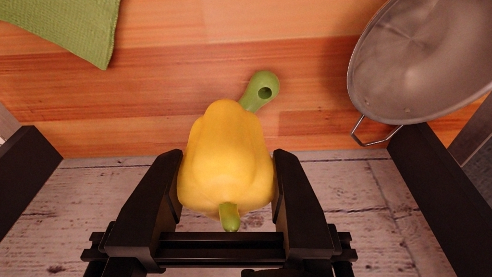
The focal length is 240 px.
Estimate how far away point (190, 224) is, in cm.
18.5
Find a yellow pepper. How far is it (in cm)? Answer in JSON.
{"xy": [211, 159], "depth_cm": 9.7}
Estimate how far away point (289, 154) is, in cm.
11.2
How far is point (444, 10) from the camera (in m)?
0.146
